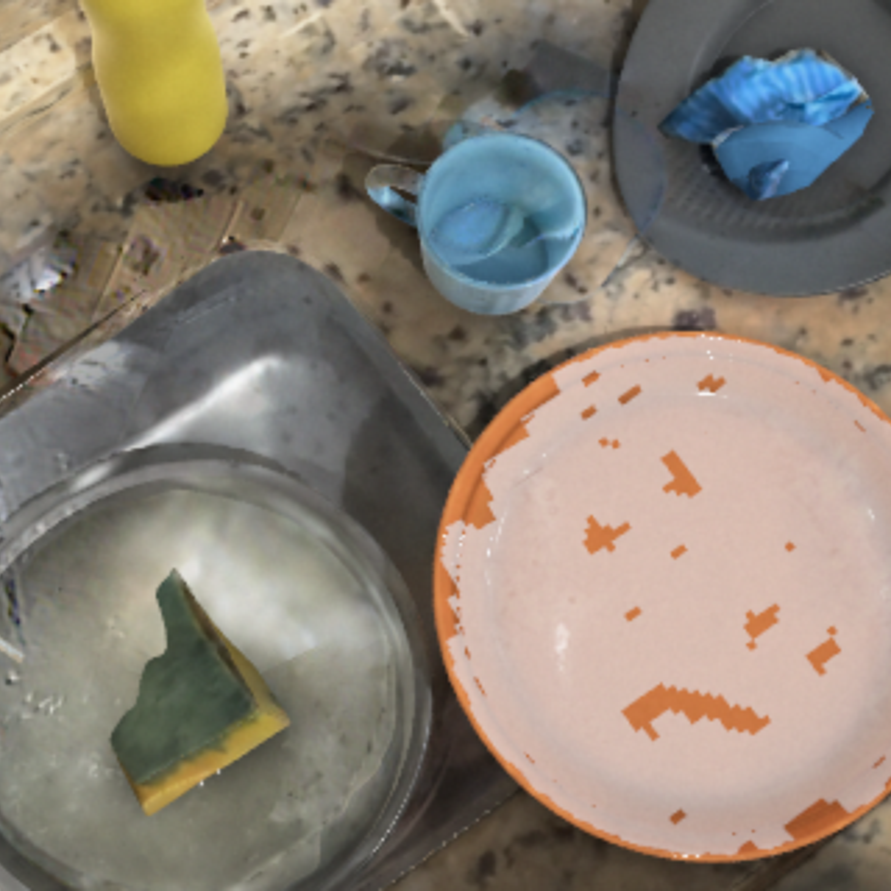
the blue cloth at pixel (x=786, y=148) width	76 mm
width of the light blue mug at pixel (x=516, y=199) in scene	80 mm
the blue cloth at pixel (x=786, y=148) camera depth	858 mm
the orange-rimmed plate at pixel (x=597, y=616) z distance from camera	851 mm
